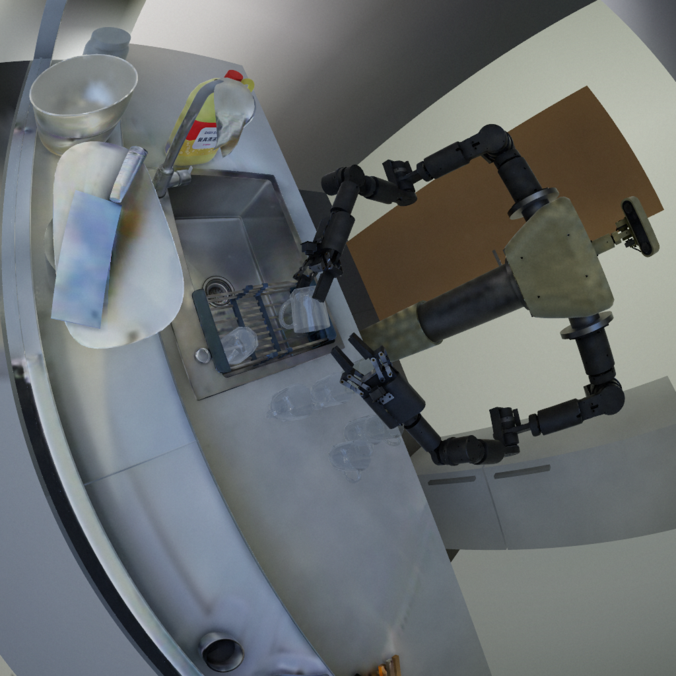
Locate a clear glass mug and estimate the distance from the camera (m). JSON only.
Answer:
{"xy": [316, 315], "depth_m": 0.659}

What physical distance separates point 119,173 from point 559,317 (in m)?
0.985

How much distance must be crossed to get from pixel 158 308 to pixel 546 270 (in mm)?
832

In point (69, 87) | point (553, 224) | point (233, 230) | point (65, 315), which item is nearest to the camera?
point (65, 315)

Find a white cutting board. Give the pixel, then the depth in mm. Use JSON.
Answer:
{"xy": [133, 289], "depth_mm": 363}

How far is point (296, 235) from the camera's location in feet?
3.184

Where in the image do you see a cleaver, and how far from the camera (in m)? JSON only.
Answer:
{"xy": [80, 284], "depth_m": 0.315}

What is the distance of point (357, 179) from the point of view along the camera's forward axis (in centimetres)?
75.2

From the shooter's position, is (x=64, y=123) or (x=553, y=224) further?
(x=553, y=224)

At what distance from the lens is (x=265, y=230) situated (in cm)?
103.4

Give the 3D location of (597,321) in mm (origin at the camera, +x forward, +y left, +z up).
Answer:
(691, -661, 41)

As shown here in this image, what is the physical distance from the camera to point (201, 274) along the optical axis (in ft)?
3.124

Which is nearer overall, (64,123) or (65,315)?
(65,315)

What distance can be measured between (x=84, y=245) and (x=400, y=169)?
894 mm

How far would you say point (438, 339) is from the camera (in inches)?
41.73

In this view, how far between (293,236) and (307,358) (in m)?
0.371

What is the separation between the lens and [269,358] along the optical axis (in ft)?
2.654

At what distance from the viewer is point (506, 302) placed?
856 millimetres

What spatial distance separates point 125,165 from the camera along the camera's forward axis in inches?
14.98

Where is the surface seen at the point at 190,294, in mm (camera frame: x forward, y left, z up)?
(690, 322, 94)

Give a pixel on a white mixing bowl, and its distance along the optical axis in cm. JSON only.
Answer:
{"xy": [109, 85], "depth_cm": 42.1}
